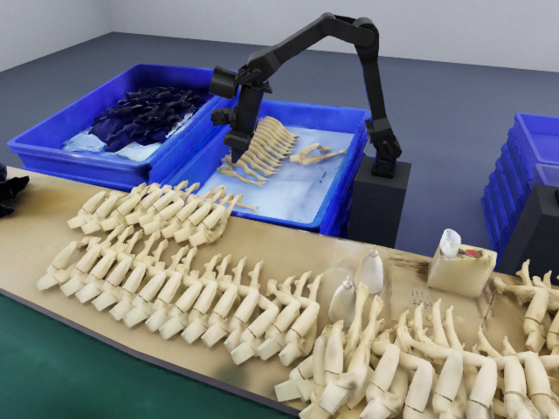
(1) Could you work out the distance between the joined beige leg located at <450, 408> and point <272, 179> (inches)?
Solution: About 34.2 in.
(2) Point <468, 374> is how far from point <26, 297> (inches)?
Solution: About 30.8 in.
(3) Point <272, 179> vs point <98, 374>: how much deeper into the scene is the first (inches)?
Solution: About 22.3 in.
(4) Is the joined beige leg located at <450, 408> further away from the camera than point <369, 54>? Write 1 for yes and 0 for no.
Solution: 0
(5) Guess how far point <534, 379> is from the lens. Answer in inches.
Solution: About 19.7 in.
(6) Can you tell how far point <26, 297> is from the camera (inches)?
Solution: About 30.3 in.
